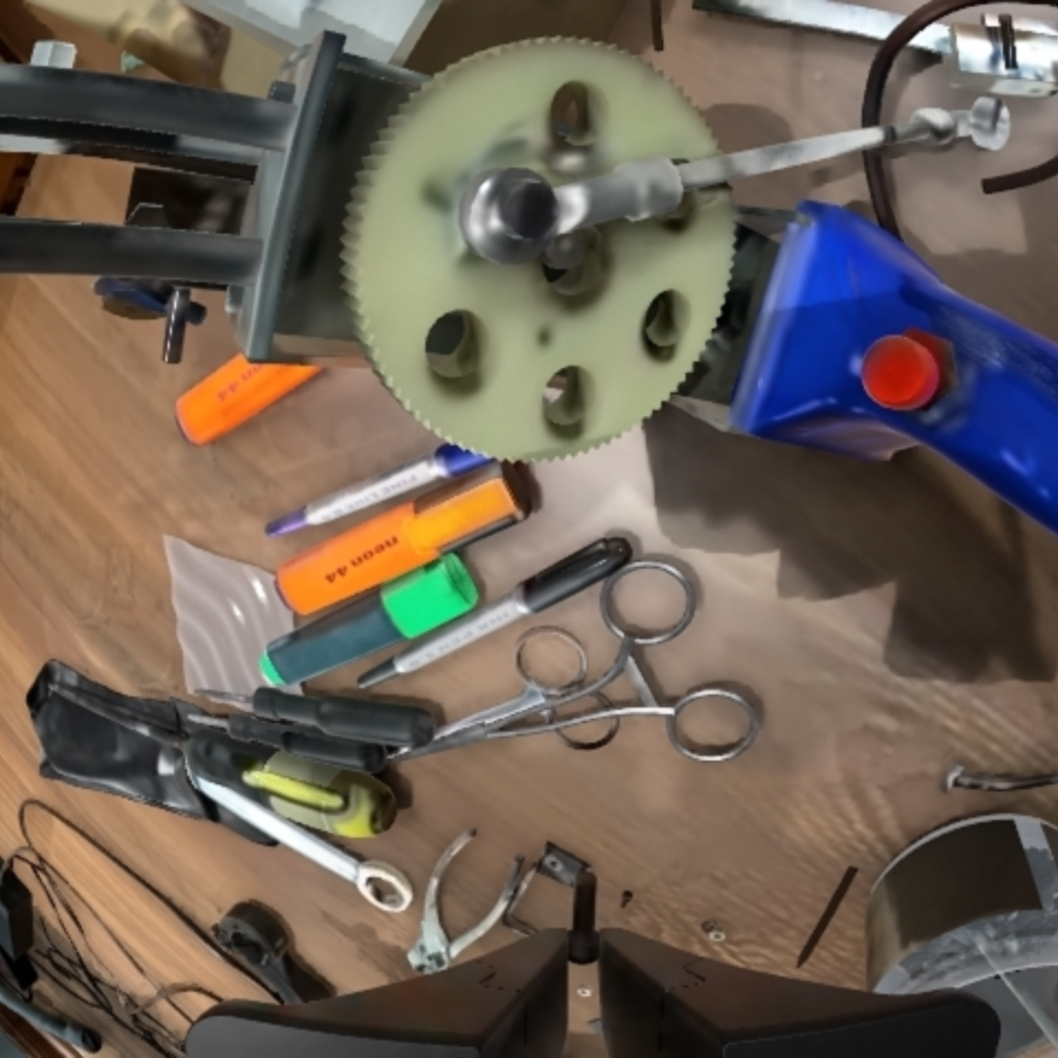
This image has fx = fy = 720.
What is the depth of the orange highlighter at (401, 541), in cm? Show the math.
Actual size ≈ 2.3 cm
Endpoints: (388, 511), (413, 568)
Size in pixels = √((413 − 388)² + (568 − 511)²) = 62 px
Distance from the camera = focal length × actual size / size in pixels = 720 × 2.3 / 62 = 26.7 cm
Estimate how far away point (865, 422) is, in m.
0.139
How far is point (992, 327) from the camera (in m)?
0.116
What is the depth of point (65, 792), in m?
0.439
